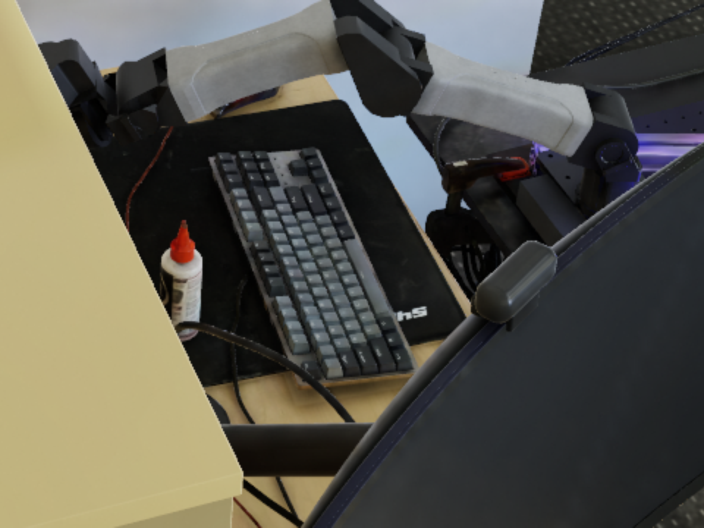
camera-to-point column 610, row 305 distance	5.0 feet.
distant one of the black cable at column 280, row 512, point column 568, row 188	Point column 568, row 188.
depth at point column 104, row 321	3.4 feet.
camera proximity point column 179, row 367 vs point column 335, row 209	Point column 179, row 367.
